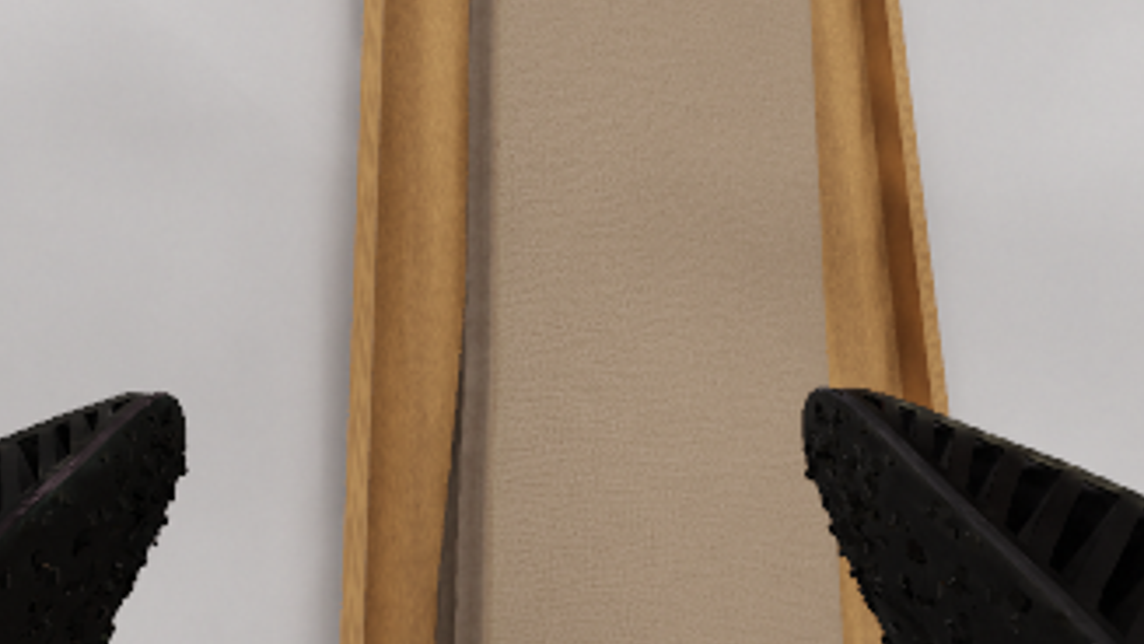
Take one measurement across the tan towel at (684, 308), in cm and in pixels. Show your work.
Real span ≈ 16.7 cm
Edges: (461, 308), (824, 308)
Span in pixels = 824 - 461 = 363 px
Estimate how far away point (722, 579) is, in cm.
26.6
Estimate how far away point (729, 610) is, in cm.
26.5
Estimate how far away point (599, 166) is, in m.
0.291
